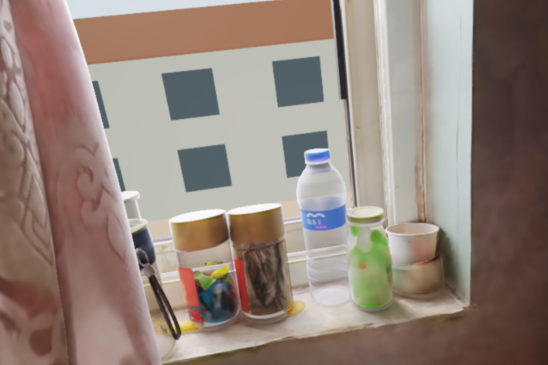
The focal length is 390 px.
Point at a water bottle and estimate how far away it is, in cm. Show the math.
Pixel: (324, 222)
Opposite edges: (319, 148), (327, 304)
Apparent span = sqrt((327 - 319)**2 + (304 - 148)**2) = 156 px
Real span ~ 21.4 cm
Distance from the camera = focal length * real span / apparent span = 390 * 21.4 / 156 = 53.5 cm
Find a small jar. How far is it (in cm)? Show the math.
Pixel: (369, 267)
Opposite edges: (368, 206), (370, 306)
Apparent span = sqrt((370 - 368)**2 + (306 - 206)**2) = 100 px
Real span ~ 13.4 cm
Distance from the camera = focal length * real span / apparent span = 390 * 13.4 / 100 = 52.3 cm
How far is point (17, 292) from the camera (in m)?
0.272
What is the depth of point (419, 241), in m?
0.534
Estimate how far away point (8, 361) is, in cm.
27.7
